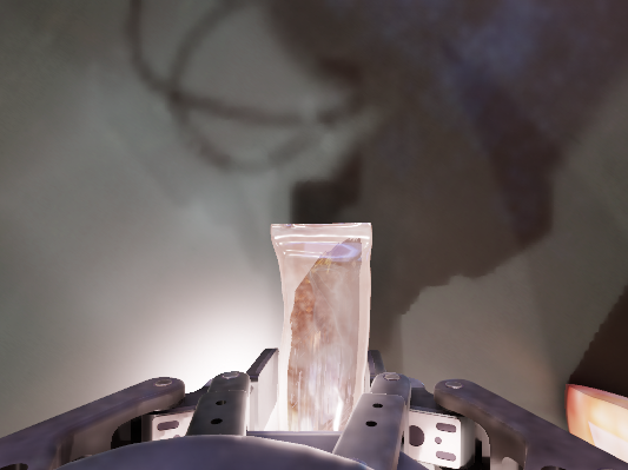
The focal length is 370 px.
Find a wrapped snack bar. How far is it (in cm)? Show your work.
Pixel: (322, 357)
Endpoints: (284, 326), (369, 326)
Size in the image = 369 - 284 = 85 px
True size ≈ 3.5 cm
Depth = focal length · true size / size in the image = 370 · 3.5 / 85 = 15.2 cm
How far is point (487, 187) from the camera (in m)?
0.216
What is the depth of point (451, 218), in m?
0.215
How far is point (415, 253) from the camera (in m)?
0.215
